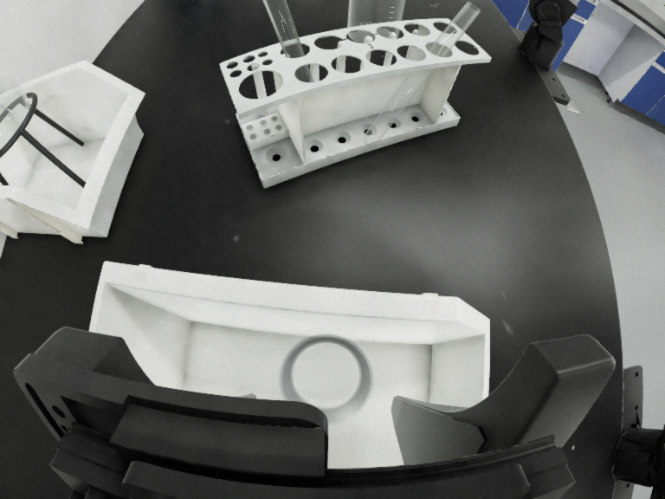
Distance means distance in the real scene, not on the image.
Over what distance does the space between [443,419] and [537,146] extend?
0.35 metres

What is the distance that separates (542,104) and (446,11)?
9.40 inches

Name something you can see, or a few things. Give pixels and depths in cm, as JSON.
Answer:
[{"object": "white test tube rack", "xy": [325, 106], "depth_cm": 25.7}, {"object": "small beaker", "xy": [319, 363], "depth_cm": 21.9}, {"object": "glass tube", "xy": [377, 132], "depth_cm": 26.0}, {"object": "black tripod stand", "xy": [5, 149], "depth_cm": 14.7}]

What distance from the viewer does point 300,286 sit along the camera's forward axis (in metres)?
0.13

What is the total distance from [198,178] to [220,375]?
179 millimetres

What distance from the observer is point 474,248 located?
259mm

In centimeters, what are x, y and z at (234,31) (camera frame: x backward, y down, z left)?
(-36.6, -31.6, 14.3)

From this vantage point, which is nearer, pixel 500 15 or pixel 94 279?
pixel 94 279

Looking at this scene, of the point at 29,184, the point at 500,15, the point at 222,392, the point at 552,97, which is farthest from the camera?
the point at 500,15

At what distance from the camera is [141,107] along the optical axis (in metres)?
0.31

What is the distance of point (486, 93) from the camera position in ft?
1.08

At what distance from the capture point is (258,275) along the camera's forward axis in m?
0.25

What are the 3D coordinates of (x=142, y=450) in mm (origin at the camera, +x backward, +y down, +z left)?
(-29, 26, 24)

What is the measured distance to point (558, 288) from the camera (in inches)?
9.72

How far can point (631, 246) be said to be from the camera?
1129mm

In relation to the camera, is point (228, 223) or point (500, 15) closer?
point (228, 223)

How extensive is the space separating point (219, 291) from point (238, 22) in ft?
1.46

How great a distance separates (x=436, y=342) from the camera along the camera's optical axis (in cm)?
21.5
